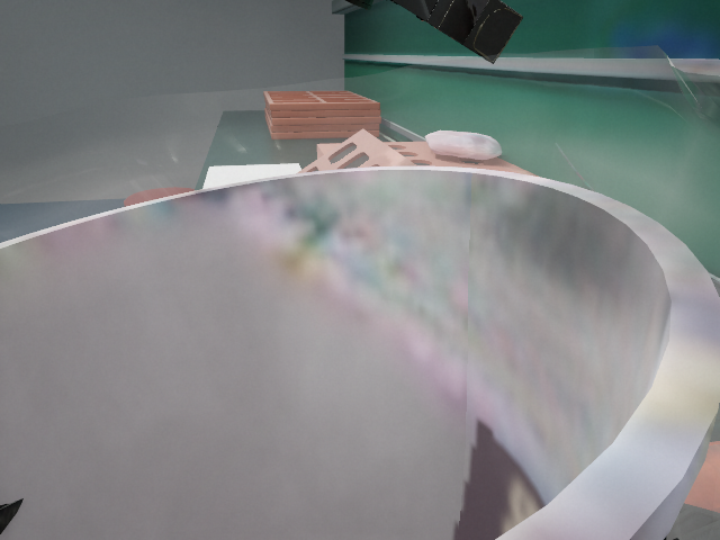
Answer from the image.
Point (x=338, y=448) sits 13 cm from the camera.
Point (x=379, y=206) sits 11 cm from the camera.
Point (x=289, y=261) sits 11 cm from the camera.
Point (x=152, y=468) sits 10 cm from the camera.
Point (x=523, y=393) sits 9 cm from the camera.
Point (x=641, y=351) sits 5 cm from the camera.
